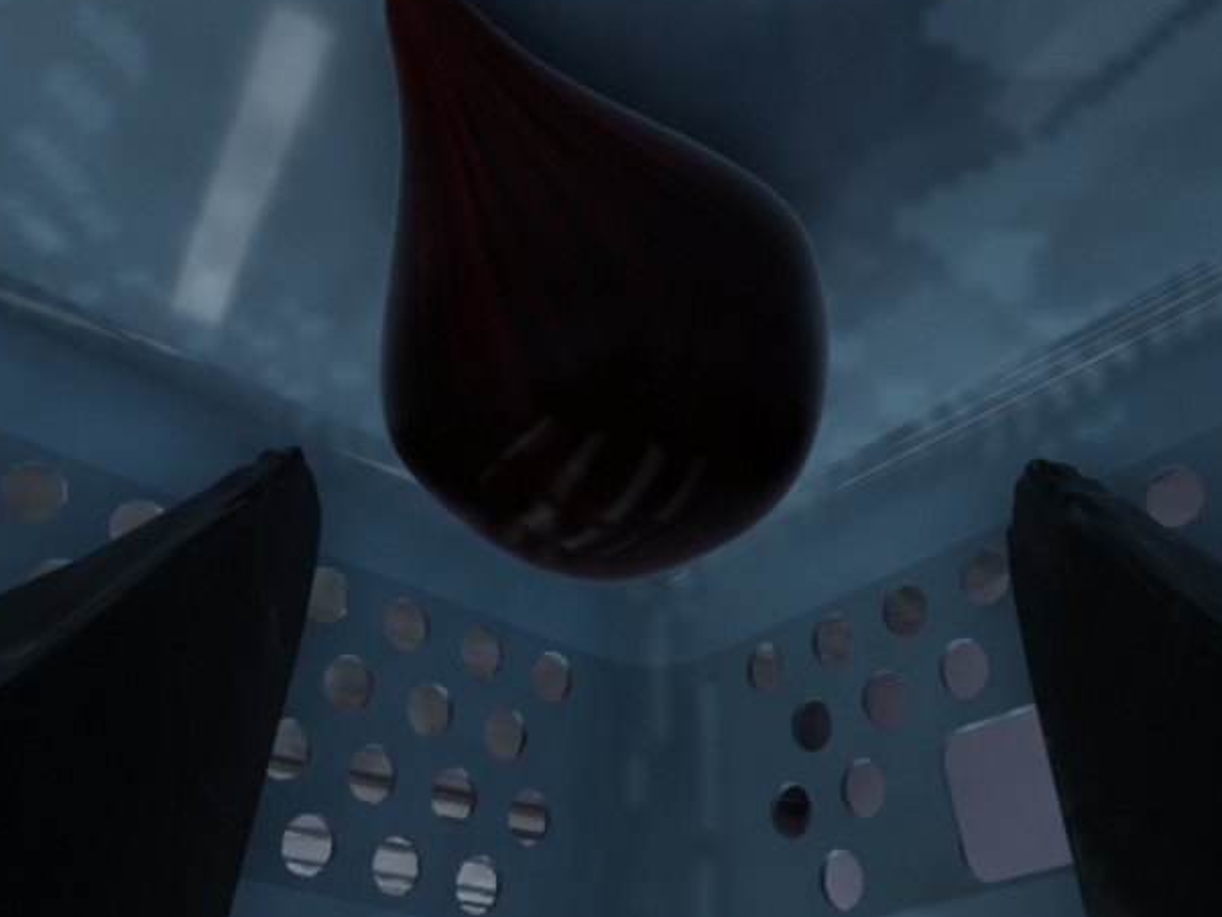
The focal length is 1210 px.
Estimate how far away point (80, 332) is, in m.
0.168
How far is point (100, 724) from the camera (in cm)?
9.8
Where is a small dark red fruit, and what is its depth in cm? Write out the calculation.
Location: (631, 295)
Edge pixels: (386, 270), (821, 278)
Size in the image = √((821 - 386)² + (278 - 270)²) = 435 px
Physical size ≈ 4.2 cm
Distance from the camera = focal length · physical size / size in the image = 1210 · 4.2 / 435 = 11.7 cm
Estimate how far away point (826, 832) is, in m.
0.183
